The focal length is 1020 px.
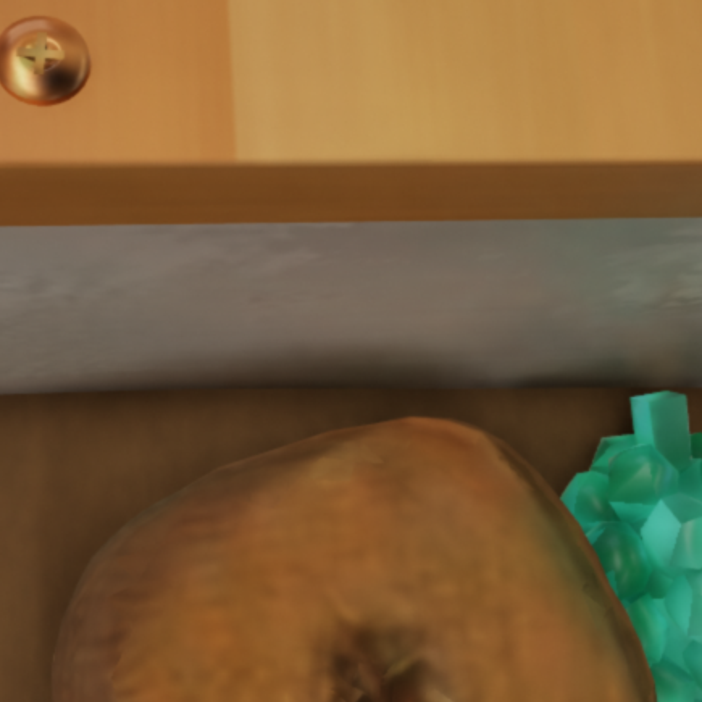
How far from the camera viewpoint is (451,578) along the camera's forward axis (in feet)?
0.361

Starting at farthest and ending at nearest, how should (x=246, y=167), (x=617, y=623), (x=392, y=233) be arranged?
(x=617, y=623) → (x=392, y=233) → (x=246, y=167)

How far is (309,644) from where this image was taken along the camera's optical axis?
10.4cm

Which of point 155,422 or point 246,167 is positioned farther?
point 155,422

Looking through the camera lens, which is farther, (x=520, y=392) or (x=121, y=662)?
(x=520, y=392)

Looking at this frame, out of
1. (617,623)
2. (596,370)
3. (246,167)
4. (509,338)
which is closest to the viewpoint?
(246,167)

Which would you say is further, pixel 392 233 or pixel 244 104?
pixel 392 233

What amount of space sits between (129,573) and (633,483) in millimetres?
72

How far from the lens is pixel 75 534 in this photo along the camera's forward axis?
14.9cm

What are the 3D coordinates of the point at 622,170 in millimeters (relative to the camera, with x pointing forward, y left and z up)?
(84, -22, 15)

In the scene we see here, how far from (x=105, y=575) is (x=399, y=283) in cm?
4.8

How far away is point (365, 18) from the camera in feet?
0.268

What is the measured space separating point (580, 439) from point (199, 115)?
114 mm

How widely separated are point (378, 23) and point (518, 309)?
5.5 centimetres

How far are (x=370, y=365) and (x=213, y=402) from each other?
1.02 inches

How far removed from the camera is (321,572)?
108 mm

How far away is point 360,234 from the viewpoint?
0.099 m

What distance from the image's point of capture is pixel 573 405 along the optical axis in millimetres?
176

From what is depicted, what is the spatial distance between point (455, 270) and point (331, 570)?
35 millimetres

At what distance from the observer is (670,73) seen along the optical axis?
3.35 inches

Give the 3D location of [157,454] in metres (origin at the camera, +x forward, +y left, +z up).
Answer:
(0.155, 0.030, -0.016)

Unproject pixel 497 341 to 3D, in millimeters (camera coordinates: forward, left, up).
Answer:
(144, -21, 1)

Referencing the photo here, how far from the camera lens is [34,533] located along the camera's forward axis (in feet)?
0.486
